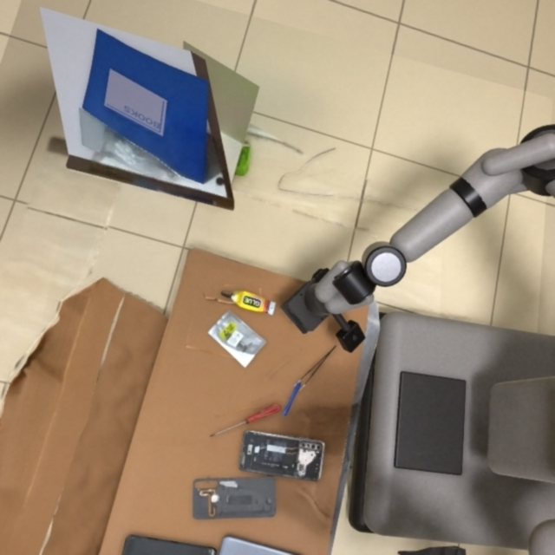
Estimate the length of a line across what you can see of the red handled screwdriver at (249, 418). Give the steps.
Physical size ≈ 14.7 cm
Edge pixels: (209, 436), (280, 405)
Size in pixels = √((280 − 209)² + (436 − 405)²) = 77 px
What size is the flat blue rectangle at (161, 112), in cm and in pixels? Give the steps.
Physical size ≈ 29.4 cm
Edge pixels: (88, 78), (206, 134)
Size in pixels = √((206 − 88)² + (134 − 78)²) = 131 px
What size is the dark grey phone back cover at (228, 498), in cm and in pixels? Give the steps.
Physical size ≈ 15.4 cm
Edge pixels: (192, 499), (275, 497)
Size in pixels = √((275 − 192)² + (499 − 497)²) = 83 px
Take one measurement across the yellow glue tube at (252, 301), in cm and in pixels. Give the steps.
Physical size ≈ 9.2 cm
Edge pixels: (230, 294), (274, 309)
Size in pixels = √((274 − 230)² + (309 − 294)²) = 46 px
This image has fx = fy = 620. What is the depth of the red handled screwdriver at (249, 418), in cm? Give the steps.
Distance from the camera = focal length × physical size ÷ size in pixels = 620 × 14.7 ÷ 77 = 118.4 cm
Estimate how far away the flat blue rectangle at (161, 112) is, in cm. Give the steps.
Distance from the camera = focal length × physical size ÷ size in pixels = 620 × 29.4 ÷ 131 = 139.1 cm
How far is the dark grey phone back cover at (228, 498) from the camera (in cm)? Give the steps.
Distance from the camera = focal length × physical size ÷ size in pixels = 620 × 15.4 ÷ 83 = 115.0 cm
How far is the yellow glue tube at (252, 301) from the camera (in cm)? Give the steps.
Distance from the camera = focal length × physical size ÷ size in pixels = 620 × 9.2 ÷ 46 = 124.0 cm
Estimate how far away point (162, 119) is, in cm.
140.3
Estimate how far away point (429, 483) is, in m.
1.282
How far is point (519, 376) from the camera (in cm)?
137.2
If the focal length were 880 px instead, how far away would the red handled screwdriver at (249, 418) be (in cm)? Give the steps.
Distance from the camera = focal length × physical size ÷ size in pixels = 880 × 14.7 ÷ 77 = 168.0 cm
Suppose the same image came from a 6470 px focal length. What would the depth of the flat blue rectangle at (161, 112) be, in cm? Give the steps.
Distance from the camera = focal length × physical size ÷ size in pixels = 6470 × 29.4 ÷ 131 = 1452.0 cm
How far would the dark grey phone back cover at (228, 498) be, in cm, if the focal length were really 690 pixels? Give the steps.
Distance from the camera = focal length × physical size ÷ size in pixels = 690 × 15.4 ÷ 83 = 128.0 cm
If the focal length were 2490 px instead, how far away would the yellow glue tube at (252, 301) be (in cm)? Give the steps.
Distance from the camera = focal length × physical size ÷ size in pixels = 2490 × 9.2 ÷ 46 = 498.0 cm
